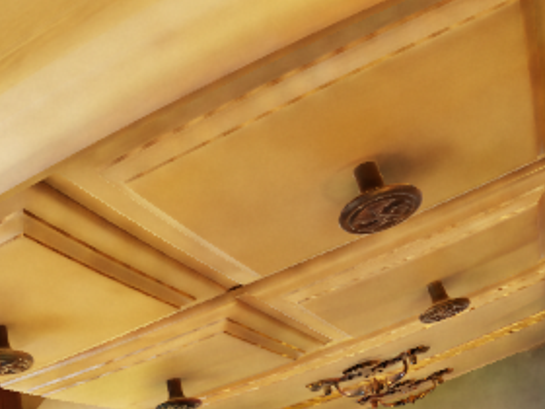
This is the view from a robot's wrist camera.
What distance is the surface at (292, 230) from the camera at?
0.261m.
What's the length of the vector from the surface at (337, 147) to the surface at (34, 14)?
0.108m.
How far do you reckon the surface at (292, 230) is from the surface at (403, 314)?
0.179m.
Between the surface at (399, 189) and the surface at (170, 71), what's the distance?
0.094m.
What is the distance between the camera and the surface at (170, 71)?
0.151m.
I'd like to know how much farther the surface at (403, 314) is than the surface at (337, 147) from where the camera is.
0.195m.
